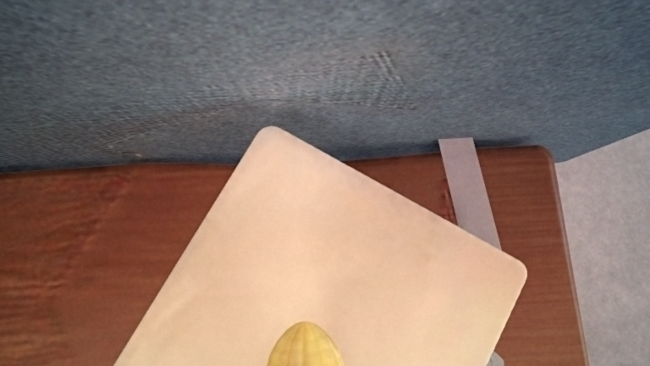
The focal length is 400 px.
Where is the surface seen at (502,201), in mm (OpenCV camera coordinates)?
(135, 14, 302)

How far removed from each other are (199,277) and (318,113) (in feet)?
0.376

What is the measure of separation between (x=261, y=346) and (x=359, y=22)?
0.479 ft

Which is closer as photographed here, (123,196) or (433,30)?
(433,30)

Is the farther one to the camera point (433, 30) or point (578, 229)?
point (578, 229)

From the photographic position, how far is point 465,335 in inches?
7.32

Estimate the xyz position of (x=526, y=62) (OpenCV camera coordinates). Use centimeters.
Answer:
(9.6, -5.7, 18.9)

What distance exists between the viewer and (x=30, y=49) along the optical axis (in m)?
0.153

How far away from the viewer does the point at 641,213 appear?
0.988 meters

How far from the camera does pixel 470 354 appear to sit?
184 mm

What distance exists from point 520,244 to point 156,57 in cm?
27.1

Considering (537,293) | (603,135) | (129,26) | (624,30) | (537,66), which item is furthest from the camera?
(603,135)

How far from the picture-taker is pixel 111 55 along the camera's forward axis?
0.160m

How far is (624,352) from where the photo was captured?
3.033 ft

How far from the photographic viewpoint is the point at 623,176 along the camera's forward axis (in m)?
1.005

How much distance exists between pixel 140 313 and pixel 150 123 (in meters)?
0.137

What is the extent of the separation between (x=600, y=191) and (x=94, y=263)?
111.5 cm

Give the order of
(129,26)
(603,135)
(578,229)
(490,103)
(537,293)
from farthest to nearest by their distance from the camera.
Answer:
(578,229)
(603,135)
(537,293)
(490,103)
(129,26)

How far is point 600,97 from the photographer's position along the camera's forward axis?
0.240 m

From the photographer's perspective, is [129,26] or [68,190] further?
[68,190]

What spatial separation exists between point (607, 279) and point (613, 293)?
0.035 meters

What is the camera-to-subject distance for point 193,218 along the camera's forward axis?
29.3 centimetres

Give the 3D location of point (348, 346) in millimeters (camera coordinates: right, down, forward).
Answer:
(11, 76, 183)
